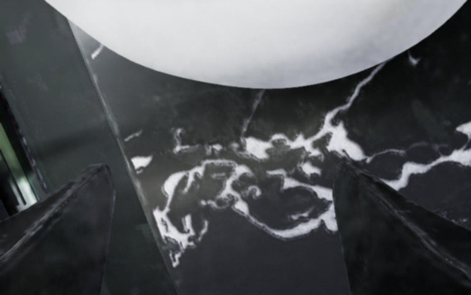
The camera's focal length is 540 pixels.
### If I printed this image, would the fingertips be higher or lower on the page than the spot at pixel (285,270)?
In the image, the fingertips appear higher than the spot at pixel (285,270).

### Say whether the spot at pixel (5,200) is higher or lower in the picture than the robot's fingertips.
The spot at pixel (5,200) is lower in the picture.

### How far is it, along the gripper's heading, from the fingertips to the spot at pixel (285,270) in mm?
Approximately 13 mm.

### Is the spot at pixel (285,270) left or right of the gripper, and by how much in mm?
For the spot at pixel (285,270): 24 mm right.

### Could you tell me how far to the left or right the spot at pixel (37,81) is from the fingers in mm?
It comes to 80 mm left.

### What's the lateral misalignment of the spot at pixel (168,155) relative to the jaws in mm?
Looks like 26 mm left.

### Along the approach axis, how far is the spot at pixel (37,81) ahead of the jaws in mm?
71 mm ahead.

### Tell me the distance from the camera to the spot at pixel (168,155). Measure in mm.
It's roughly 224 mm from the lens.

